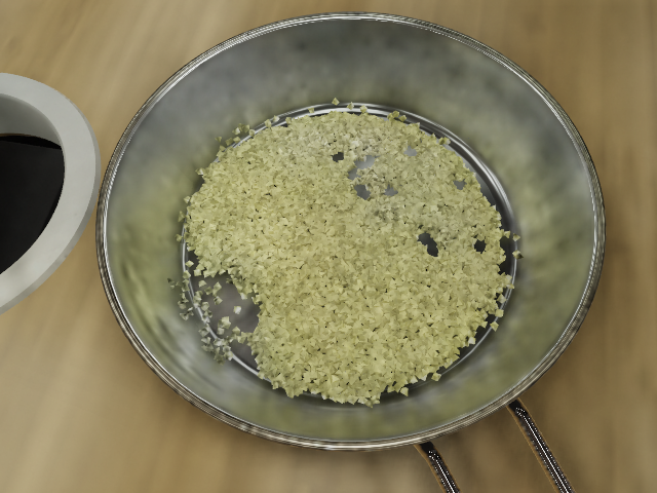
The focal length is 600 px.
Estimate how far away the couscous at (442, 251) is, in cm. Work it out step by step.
Real span ≈ 2.7 cm
Opposite edges: (399, 255), (499, 247)
Apparent span = √((499 - 399)² + (255 - 247)²) = 100 px
Depth = focal length · real span / apparent span = 600 · 2.7 / 100 = 16.2 cm
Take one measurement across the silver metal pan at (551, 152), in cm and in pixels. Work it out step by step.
Real span ≈ 11.8 cm
Opposite edges: (96, 213), (600, 275)
Apparent span = √((600 - 96)² + (275 - 213)²) = 508 px
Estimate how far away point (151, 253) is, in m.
0.154
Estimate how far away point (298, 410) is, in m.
0.136
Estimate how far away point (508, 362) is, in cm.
13.3
